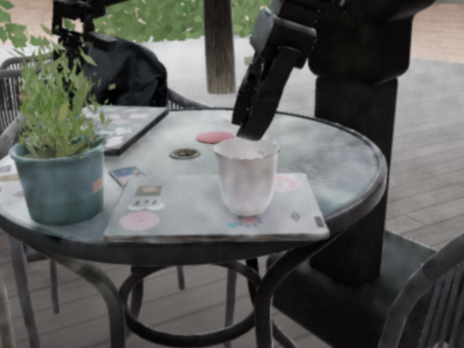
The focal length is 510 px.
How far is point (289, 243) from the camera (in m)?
0.724
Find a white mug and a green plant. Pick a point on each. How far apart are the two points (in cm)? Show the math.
White mug: pixel (236, 172), depth ≈ 68.8 cm
Green plant: pixel (53, 189), depth ≈ 74.6 cm
Difference in the image plane ≈ 26.2 cm
Depth difference = 74.6 - 68.8 = 5.8 cm
Total distance = sqrt(difference in the image plane^2 + depth difference^2) = sqrt(26.2^2 + 5.8^2) = 26.8 cm
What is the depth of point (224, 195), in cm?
72.2
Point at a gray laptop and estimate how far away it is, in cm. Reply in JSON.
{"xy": [189, 197], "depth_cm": 79.6}
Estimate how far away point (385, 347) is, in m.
0.909
